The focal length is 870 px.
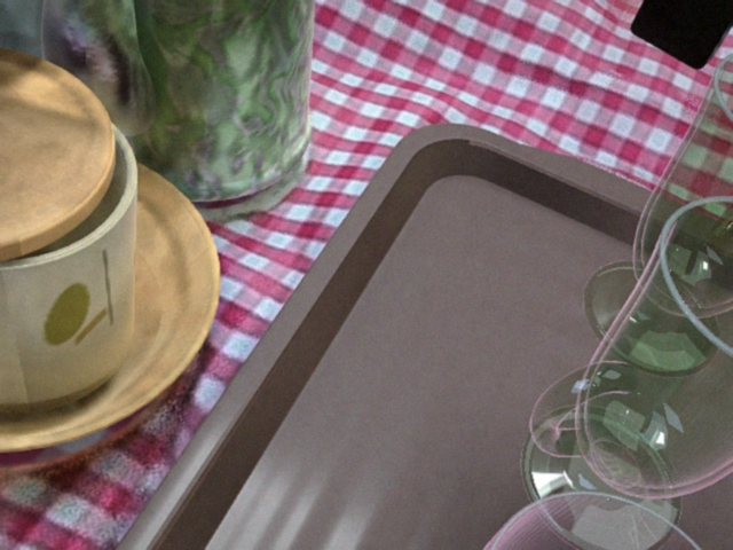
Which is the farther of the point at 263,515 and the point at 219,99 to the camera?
the point at 219,99

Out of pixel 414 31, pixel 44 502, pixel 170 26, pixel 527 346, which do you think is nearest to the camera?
pixel 44 502

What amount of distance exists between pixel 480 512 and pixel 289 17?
223 millimetres

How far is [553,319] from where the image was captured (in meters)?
0.428

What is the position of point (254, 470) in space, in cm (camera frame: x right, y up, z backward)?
(-4.4, -7.8, -34.7)

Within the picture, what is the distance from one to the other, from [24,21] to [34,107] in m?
0.163

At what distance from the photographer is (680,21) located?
0.213m

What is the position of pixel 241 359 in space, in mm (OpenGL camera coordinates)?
(-53, -36, -371)

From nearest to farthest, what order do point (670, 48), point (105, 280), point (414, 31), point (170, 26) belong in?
point (670, 48), point (105, 280), point (170, 26), point (414, 31)

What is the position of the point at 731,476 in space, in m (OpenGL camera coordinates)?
(0.163, -0.090, -0.390)

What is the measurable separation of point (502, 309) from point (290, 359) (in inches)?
4.46

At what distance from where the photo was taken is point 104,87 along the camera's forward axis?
35.0 cm

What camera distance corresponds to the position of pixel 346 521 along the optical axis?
1.120ft

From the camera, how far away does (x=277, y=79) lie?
0.395 metres

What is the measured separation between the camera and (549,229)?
467 millimetres

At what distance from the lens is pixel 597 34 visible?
0.551 meters

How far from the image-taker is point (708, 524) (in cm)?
37.2

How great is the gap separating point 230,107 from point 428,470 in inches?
7.09

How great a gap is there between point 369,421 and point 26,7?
26.6 cm

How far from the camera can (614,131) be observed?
525 mm

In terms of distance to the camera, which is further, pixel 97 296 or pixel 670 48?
pixel 97 296

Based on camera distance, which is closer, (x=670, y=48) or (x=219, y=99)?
(x=670, y=48)

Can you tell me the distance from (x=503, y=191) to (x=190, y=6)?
20.3cm
